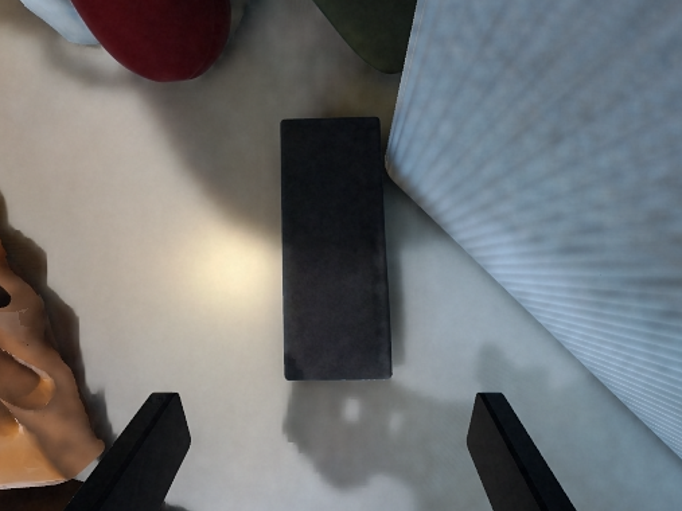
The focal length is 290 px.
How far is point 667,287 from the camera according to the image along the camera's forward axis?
0.072 m

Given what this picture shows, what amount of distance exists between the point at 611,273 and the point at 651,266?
1.4cm

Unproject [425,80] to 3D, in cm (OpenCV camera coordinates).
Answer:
(2.4, -4.9, 8.2)

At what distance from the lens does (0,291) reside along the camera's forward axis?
0.154 metres

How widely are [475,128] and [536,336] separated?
13.4cm

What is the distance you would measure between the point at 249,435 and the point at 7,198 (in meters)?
0.195

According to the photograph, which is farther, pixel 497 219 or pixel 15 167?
pixel 15 167

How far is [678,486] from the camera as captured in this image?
0.512ft

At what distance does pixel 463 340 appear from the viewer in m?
0.162

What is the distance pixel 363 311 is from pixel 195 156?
13.2 cm

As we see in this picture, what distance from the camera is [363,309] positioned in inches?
5.27

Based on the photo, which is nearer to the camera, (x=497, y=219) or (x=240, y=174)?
(x=497, y=219)

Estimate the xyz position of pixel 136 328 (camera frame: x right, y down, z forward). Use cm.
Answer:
(-11.4, 4.1, 16.5)

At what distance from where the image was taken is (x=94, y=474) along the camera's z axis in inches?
2.42

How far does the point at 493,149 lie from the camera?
0.272 ft

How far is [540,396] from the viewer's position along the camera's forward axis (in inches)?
6.29

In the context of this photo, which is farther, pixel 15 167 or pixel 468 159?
pixel 15 167
